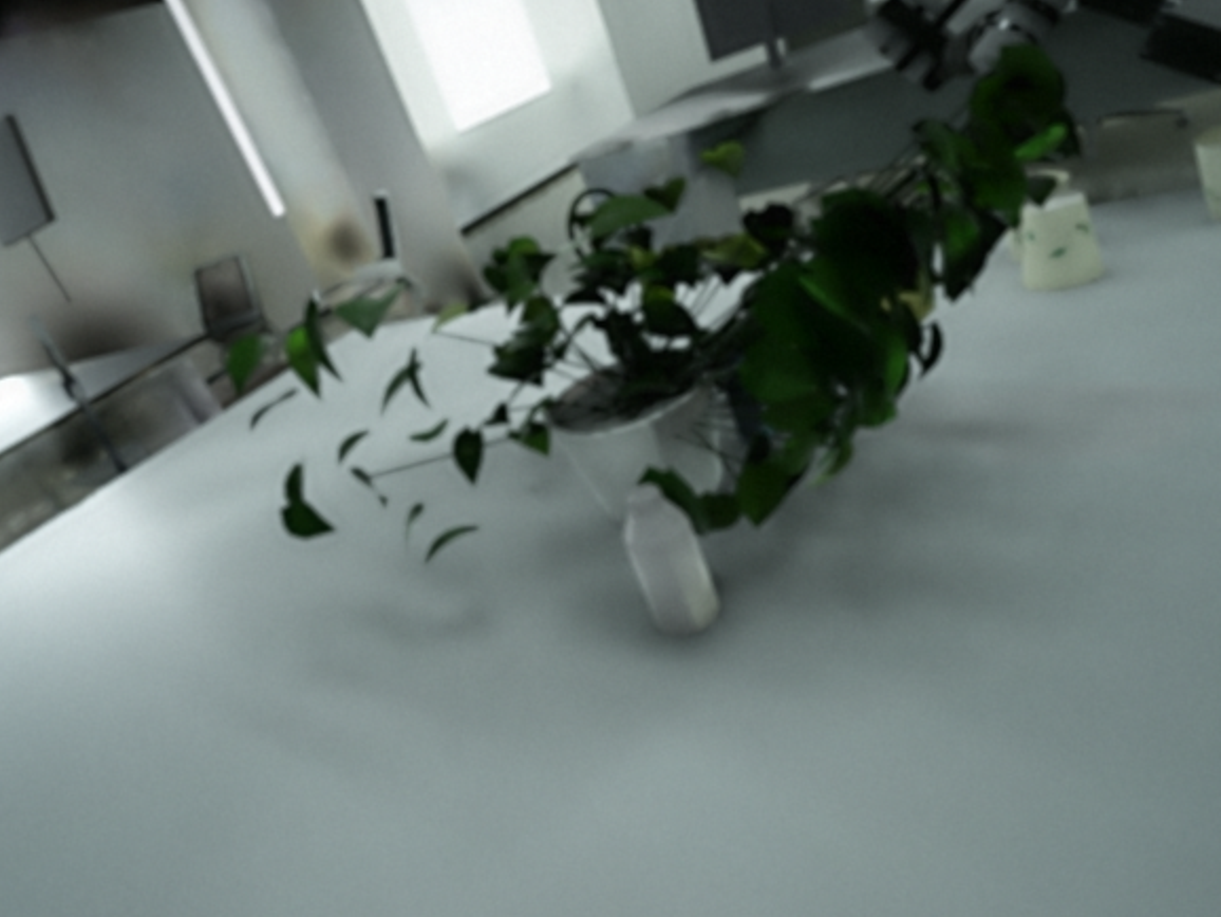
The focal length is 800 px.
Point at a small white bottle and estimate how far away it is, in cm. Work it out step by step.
Location: (651, 539)
Edges: (639, 486), (694, 631)
Span in the image = sqrt((694 - 639)**2 + (631 - 486)**2) = 155 px
Physical span ~ 11.5 cm
Distance = focal length * physical span / span in the image = 800 * 11.5 / 155 = 59.4 cm
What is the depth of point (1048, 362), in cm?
71.5
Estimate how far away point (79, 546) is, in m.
1.291
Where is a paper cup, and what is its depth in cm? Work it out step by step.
Location: (1057, 256)
Edges: (1063, 192), (1063, 288)
Span in the image = 288 - 192 = 96 px
Physical span ~ 10.2 cm
Distance = focal length * physical span / span in the image = 800 * 10.2 / 96 = 85.0 cm
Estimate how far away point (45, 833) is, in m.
0.657
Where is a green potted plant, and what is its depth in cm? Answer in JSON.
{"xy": [795, 353], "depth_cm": 50.2}
